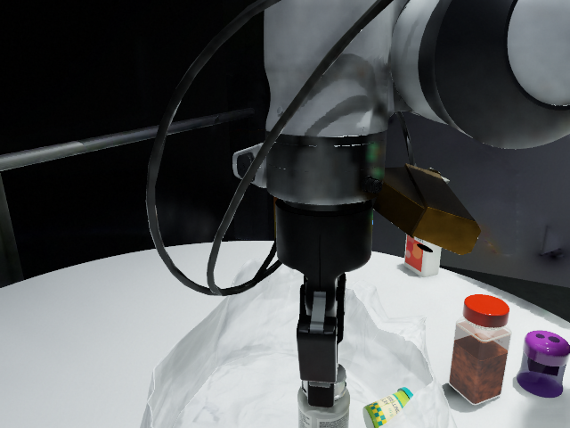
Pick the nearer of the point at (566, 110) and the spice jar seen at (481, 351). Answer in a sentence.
Of the point at (566, 110) and the spice jar seen at (481, 351), the camera is closer to the point at (566, 110).
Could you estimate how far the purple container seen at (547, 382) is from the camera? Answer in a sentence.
The camera is separated from the purple container seen at (547, 382) by 48.4 cm.
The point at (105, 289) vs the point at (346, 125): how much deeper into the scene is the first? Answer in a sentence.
With the point at (346, 125) set to zero depth, the point at (105, 289) sits at 44.6 cm.
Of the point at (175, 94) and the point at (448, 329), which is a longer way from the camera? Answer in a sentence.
Between the point at (448, 329) and the point at (175, 94), the one that lies farther from the camera is the point at (448, 329).
